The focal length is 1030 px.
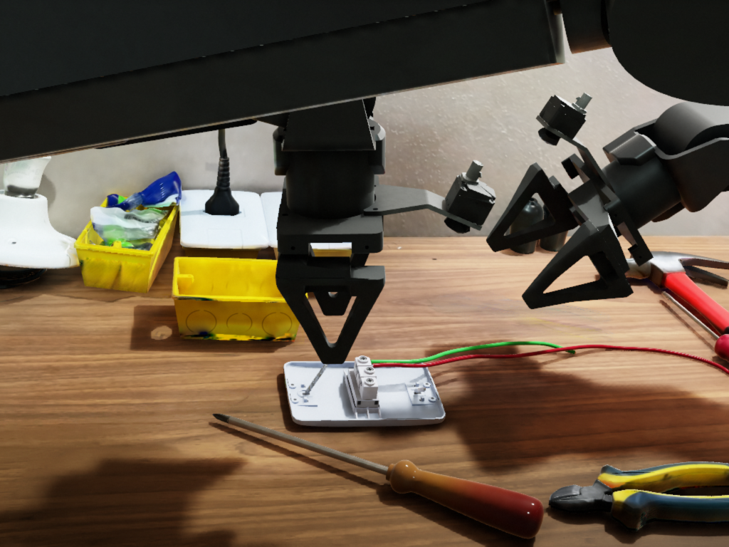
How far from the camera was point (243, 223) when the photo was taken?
3.155 feet

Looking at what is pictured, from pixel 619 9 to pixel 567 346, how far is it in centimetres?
66.4

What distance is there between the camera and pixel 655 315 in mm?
1012

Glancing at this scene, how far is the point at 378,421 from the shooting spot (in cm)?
79.0

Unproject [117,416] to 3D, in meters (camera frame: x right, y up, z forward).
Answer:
(-0.186, -0.107, 0.772)

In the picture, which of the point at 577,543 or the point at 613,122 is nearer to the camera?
the point at 577,543

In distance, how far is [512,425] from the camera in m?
0.818

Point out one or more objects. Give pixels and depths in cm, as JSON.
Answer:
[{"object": "red wire", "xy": [384, 365], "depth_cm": 83.0}, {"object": "empty yellow wall box", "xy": [248, 298], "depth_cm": 86.0}, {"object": "green wire", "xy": [480, 347], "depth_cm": 88.8}, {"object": "white socket outlet", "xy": [389, 392], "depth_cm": 83.5}, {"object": "screwdriver", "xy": [468, 501], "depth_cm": 70.0}]

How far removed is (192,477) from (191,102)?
1.418ft

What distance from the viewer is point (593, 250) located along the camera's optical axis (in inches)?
30.14

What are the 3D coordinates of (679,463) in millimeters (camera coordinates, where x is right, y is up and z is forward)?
(234, -141, 765)

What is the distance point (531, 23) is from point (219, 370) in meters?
0.583

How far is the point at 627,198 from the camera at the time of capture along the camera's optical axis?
31.61 inches

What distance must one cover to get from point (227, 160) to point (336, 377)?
24.1cm

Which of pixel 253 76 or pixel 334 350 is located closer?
pixel 253 76

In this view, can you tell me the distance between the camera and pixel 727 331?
0.965 metres

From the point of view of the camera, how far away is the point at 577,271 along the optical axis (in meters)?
1.080

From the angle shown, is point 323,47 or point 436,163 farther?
point 436,163
